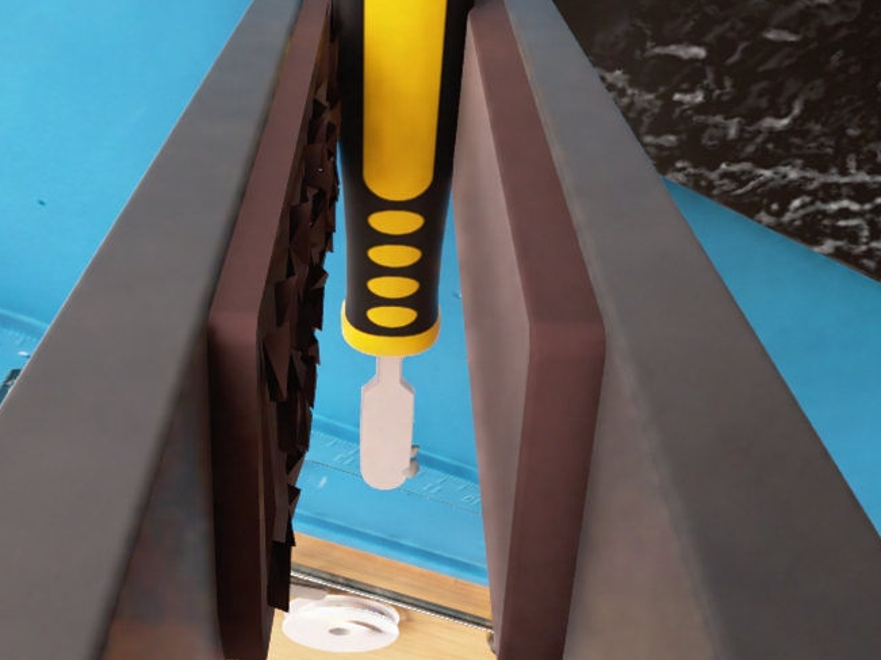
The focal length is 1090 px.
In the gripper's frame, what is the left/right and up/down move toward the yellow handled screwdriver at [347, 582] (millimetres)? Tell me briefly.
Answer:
Move the gripper 12 millimetres left and 157 millimetres down.
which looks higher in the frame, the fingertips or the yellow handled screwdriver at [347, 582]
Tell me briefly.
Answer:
The fingertips are higher in the frame.
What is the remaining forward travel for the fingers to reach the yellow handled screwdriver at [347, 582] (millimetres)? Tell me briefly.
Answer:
100 millimetres forward.
